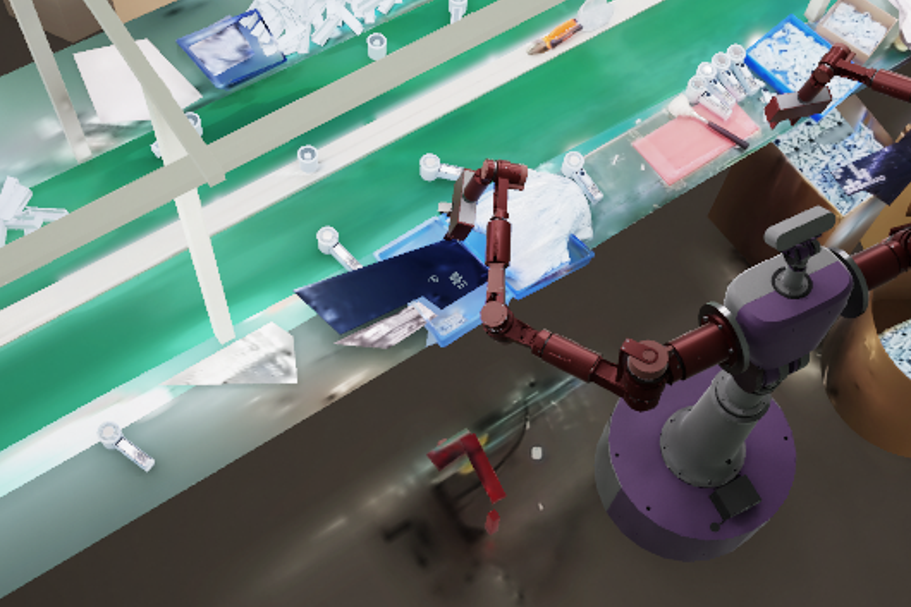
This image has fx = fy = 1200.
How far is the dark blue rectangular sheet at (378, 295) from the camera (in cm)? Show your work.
Physical span ≈ 44.5 cm
Edges: (320, 315), (481, 261)
Span in pixels = √((481 - 320)² + (315 - 261)²) = 170 px
Distance = focal length × physical span / span in pixels = 1200 × 44.5 / 170 = 314.1 cm
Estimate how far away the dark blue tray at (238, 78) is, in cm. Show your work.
Physical span ≈ 23.5 cm
Edges: (199, 66), (271, 31)
Span in pixels = √((271 - 199)² + (66 - 31)²) = 80 px
Distance = focal length × physical span / span in pixels = 1200 × 23.5 / 80 = 352.5 cm
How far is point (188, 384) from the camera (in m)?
3.02
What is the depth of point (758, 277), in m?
2.69
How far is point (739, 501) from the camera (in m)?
3.42
